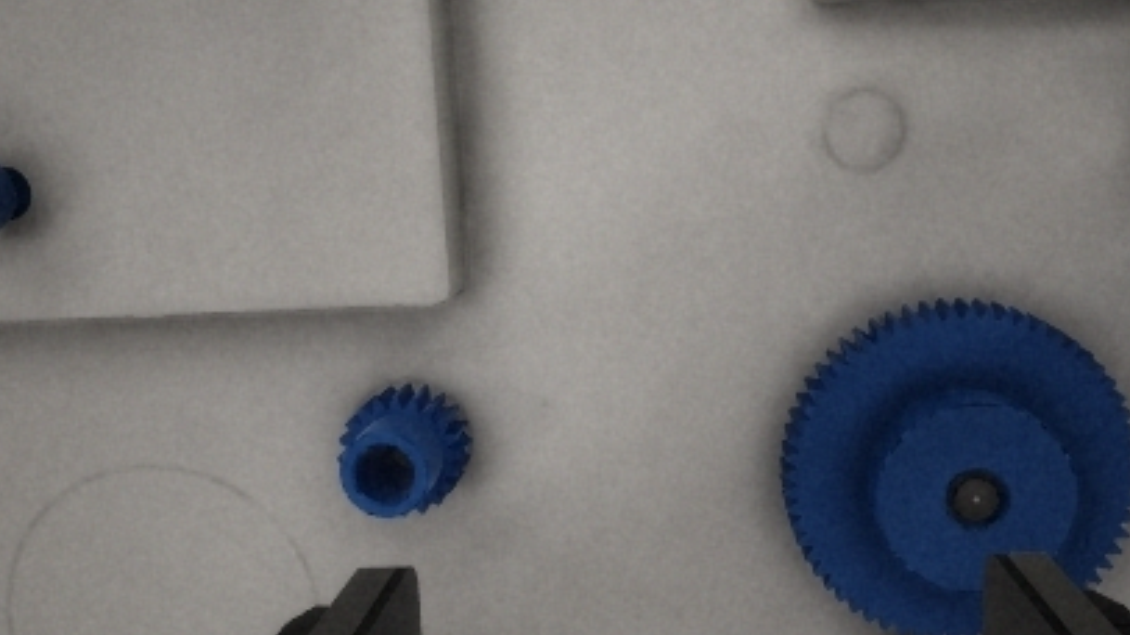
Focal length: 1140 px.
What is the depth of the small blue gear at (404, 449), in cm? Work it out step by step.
True size ~ 2.6 cm
Edges: (359, 507), (445, 399)
Size in the image = sqrt((445 - 359)**2 + (507 - 399)**2) = 138 px
Depth = focal length * true size / size in the image = 1140 * 2.6 / 138 = 21.5 cm
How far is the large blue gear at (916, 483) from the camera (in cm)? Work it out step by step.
True size ~ 6.2 cm
Edges: (796, 542), (1115, 387)
Size in the image = sqrt((1115 - 796)**2 + (542 - 387)**2) = 355 px
Depth = focal length * true size / size in the image = 1140 * 6.2 / 355 = 19.9 cm
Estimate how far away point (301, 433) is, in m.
0.21
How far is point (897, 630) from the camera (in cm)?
20.7
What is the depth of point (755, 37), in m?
0.20
